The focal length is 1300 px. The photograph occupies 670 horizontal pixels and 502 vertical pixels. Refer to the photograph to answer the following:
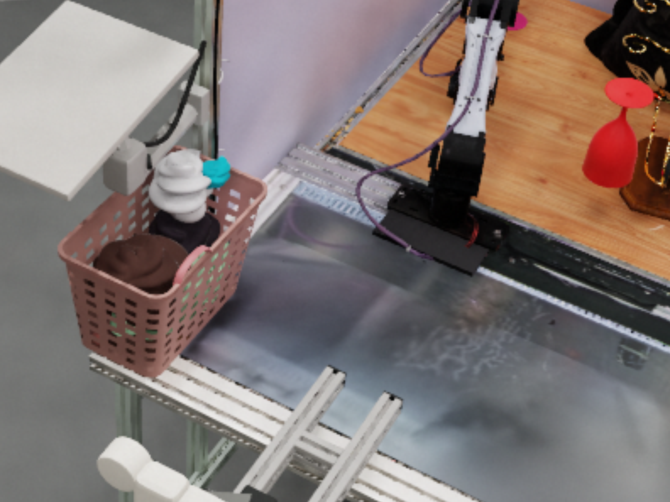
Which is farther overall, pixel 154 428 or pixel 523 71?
pixel 154 428

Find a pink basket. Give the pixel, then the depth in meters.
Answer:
(78, 269), 1.767 meters

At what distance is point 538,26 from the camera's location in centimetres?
263.5

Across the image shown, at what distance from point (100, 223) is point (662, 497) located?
865 millimetres

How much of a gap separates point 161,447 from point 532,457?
1117 millimetres

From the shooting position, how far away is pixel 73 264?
1.753 m

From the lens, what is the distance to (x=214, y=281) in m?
1.883

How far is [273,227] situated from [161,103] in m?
1.563

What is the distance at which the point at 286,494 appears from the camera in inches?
105.18

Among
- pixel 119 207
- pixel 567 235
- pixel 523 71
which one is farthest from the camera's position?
pixel 523 71

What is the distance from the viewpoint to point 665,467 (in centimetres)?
183.0

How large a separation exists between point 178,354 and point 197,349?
3.2cm

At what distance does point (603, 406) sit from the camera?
190.2 centimetres

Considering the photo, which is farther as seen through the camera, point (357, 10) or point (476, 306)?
point (357, 10)

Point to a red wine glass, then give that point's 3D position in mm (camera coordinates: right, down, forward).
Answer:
(606, 159), at (434, -146, 2088)

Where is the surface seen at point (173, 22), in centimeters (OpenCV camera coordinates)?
(-48.7, -68.8, 389.1)

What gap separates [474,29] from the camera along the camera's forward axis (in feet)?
6.890

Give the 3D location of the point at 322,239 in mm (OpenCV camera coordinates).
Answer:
(-21, -19, 2112)

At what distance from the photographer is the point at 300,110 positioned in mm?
2262
